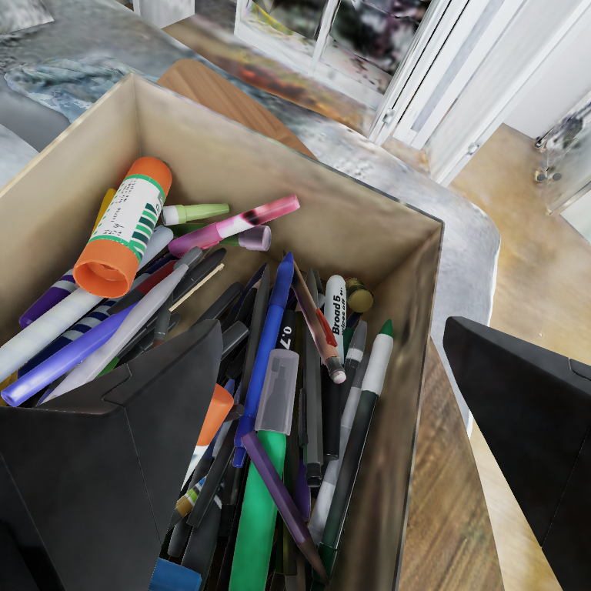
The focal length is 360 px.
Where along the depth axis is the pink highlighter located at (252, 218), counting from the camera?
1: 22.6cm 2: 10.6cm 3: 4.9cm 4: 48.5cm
1

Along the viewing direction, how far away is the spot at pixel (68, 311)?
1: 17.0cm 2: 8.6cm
1

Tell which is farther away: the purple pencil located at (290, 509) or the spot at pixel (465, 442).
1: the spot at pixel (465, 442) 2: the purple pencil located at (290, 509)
1

